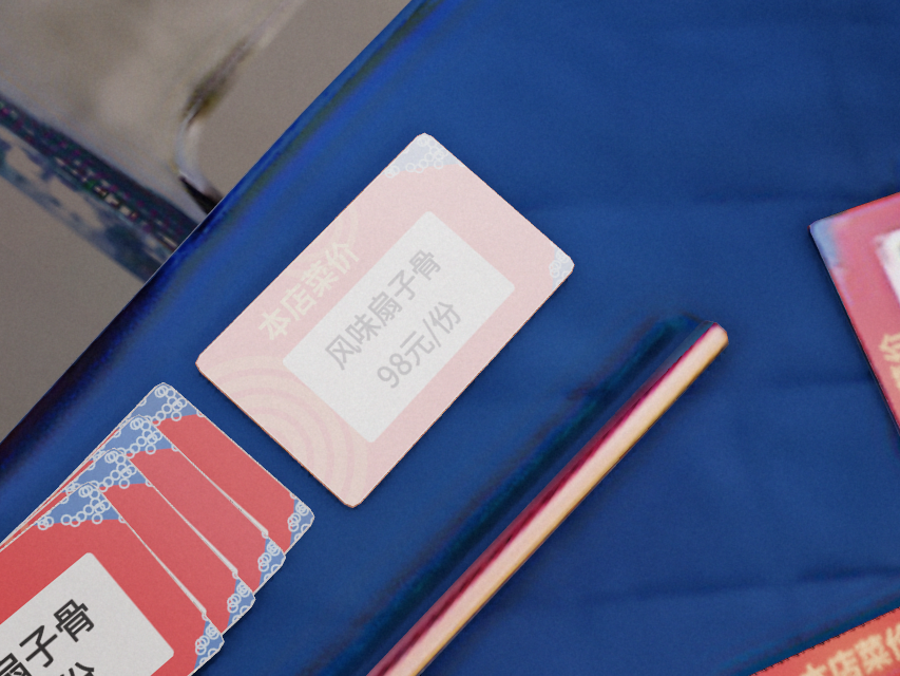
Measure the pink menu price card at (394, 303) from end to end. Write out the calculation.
Actual span ≈ 9.2 cm
Edges: (272, 438), (496, 192)
Apparent span = √((496 - 272)² + (438 - 192)²) = 333 px
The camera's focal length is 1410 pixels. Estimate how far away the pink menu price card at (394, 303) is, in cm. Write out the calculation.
Depth = focal length · actual span / apparent span = 1410 · 9.2 / 333 = 39.0 cm
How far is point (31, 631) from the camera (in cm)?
34.5
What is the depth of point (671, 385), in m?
0.374
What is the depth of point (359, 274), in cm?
37.9
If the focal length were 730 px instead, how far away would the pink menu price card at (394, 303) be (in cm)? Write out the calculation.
Depth = focal length · actual span / apparent span = 730 · 9.2 / 333 = 20.2 cm
